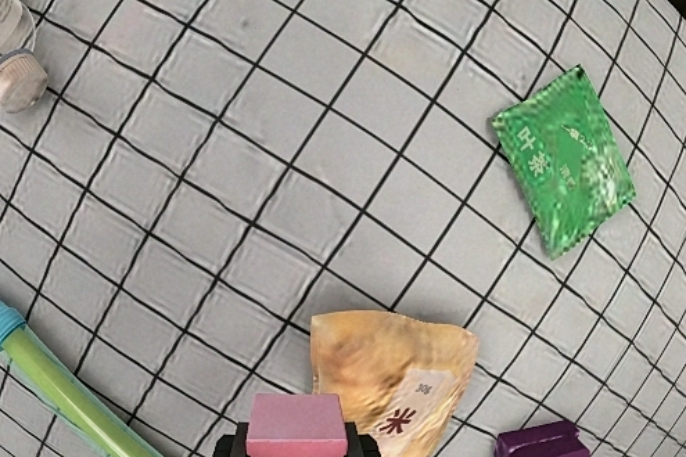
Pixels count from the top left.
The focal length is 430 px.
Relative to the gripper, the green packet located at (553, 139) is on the right.
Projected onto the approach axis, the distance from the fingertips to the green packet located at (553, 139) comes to 9.5 cm.
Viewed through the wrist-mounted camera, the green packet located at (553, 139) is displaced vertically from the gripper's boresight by 12.5 cm up.
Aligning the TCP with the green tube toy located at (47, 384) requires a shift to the left.
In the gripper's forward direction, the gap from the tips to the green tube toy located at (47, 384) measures 7.3 cm.
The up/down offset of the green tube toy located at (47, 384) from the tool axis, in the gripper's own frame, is 2.2 cm down.
